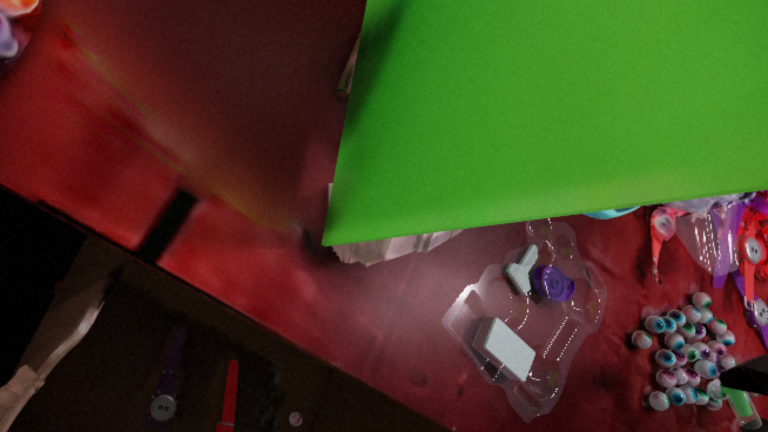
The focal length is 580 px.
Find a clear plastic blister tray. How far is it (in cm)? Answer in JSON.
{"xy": [540, 308], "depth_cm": 54.5}
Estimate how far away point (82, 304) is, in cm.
49.4
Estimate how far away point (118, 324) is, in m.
0.751
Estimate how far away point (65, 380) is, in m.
0.712
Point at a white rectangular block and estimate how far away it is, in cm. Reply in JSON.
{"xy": [490, 335], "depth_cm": 51.1}
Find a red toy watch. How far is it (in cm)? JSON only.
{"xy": [748, 248], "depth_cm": 70.6}
